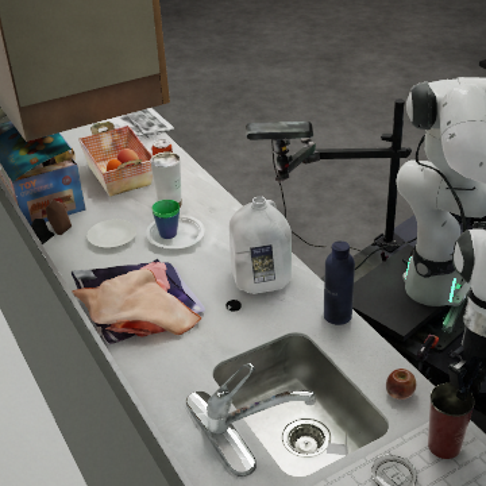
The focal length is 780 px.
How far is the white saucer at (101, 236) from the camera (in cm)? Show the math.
Real span ≈ 14.2 cm
Edge pixels: (87, 237), (136, 229)
Span in the image = √((136 - 87)² + (237 - 229)²) = 50 px
Depth = focal length · real span / span in the image = 780 · 14.2 / 50 = 221.5 cm
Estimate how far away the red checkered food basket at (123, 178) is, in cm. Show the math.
Real span ≈ 18.8 cm
Edge pixels: (93, 173), (141, 141)
Span in the image = √((141 - 93)² + (173 - 141)²) = 58 px
Depth = focal length · real span / span in the image = 780 · 18.8 / 58 = 252.8 cm
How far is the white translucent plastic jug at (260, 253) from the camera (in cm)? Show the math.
Real span ≈ 25.1 cm
Edge pixels: (260, 197), (260, 292)
Span in the image = 292 - 197 = 95 px
Depth = focal length · real span / span in the image = 780 · 25.1 / 95 = 206.1 cm
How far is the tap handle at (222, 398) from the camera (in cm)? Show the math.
Real span ≈ 12.6 cm
Edge pixels: (211, 418), (243, 366)
Span in the image = √((243 - 211)² + (418 - 366)²) = 61 px
Depth = focal length · real span / span in the image = 780 · 12.6 / 61 = 161.1 cm
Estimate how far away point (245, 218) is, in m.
1.965
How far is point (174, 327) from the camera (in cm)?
191.8
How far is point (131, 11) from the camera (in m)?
1.695
